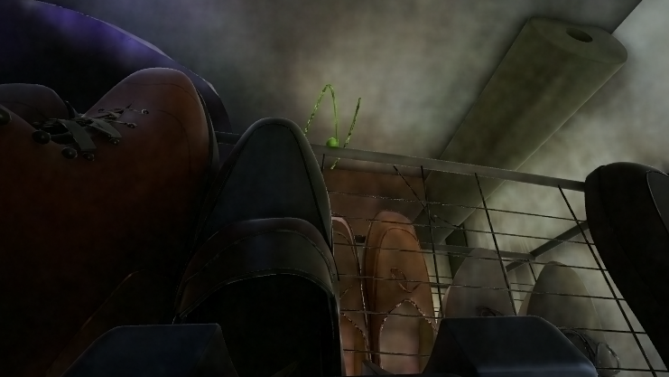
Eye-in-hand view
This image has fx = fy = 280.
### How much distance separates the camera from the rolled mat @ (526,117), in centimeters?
44.5

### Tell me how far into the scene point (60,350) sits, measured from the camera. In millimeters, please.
110

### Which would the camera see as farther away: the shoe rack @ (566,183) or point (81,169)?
shoe rack @ (566,183)

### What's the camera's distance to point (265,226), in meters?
0.150

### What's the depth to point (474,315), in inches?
14.5

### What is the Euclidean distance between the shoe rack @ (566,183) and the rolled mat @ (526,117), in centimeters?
15.6

